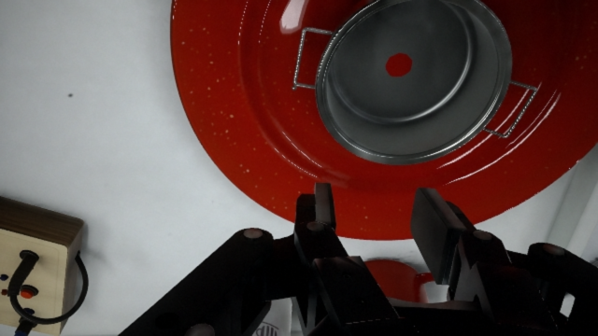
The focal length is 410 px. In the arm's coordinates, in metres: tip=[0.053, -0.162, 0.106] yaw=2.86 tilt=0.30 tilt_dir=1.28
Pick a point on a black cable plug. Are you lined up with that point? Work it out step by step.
Black cable plug: at (24, 265)
Spot straight below the gripper: (351, 92)
Gap right in the image ≈ -0.233 m
Gap up in the image ≈ -0.141 m
Image right, in the arm's axes = (cos(yaw), sin(yaw)) = (cos(2.86), sin(2.86)) = (-0.961, 0.278)
Image up, in the arm's axes = (-sin(yaw), cos(yaw)) = (-0.278, -0.961)
Move = gap right × image right + gap up × image up = -0.233 × (-0.961, 0.278) + (-0.141) × (-0.278, -0.961) = (0.263, 0.071) m
Goal = tip + move = (0.053, -0.162) + (0.263, 0.071) = (0.316, -0.091) m
Distance to move = √(0.263² + 0.071²) = 0.272 m
Lined up (within 0.02 m)? 0.272 ≥ 0.02, so no
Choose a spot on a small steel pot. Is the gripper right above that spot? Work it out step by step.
Small steel pot: at (421, 100)
Spot straight below the gripper: (351, 92)
Gap right in the image ≈ 0.044 m
Gap up in the image ≈ -0.003 m
Image right, in the arm's axes = (cos(yaw), sin(yaw)) = (cos(2.86), sin(2.86)) = (-0.961, 0.278)
Image up, in the arm's axes = (-sin(yaw), cos(yaw)) = (-0.278, -0.961)
Move = gap right × image right + gap up × image up = 0.044 × (-0.961, 0.278) + (-0.003) × (-0.278, -0.961) = (-0.041, 0.015) m
Goal = tip + move = (0.053, -0.162) + (-0.041, 0.015) = (0.012, -0.147) m
Distance to move = √((-0.041)² + 0.015²) = 0.044 m
Lined up (within 0.02 m)? 0.044 ≥ 0.02, so no
